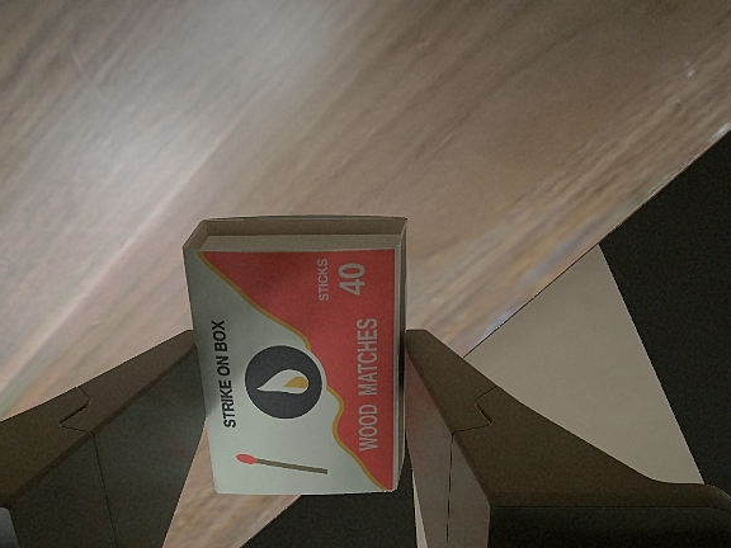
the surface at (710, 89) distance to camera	0.26 metres
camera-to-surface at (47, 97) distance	0.26 metres
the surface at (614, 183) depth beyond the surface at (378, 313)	0.12 metres
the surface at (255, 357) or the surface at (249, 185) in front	the surface at (255, 357)
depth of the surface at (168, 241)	0.28 metres
